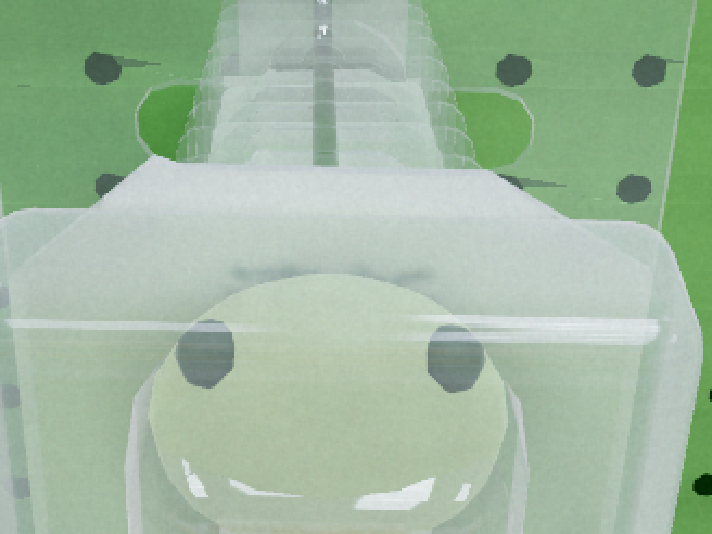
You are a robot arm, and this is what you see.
Check if the surface at x=159, y=148 is closer to camera than the clear plastic pack near x=259, y=433.
1) No
2) Yes
Answer: 1
Let me know whether the surface at x=192, y=194 is farther from the camera than 3 centimeters.
1) No
2) Yes
Answer: 2
Work out how far the surface at x=302, y=179 is from the camera's viewpoint.
1) 8 centimeters
2) 13 centimeters
3) 22 centimeters
4) 5 centimeters
Answer: 1
